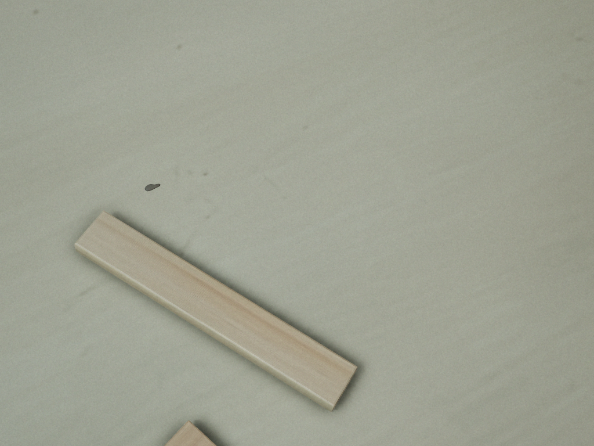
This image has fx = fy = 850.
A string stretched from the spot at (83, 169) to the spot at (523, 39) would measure 20.2 cm.
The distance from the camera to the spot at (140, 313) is 29.6 cm.
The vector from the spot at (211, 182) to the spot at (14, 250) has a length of 7.6 cm.
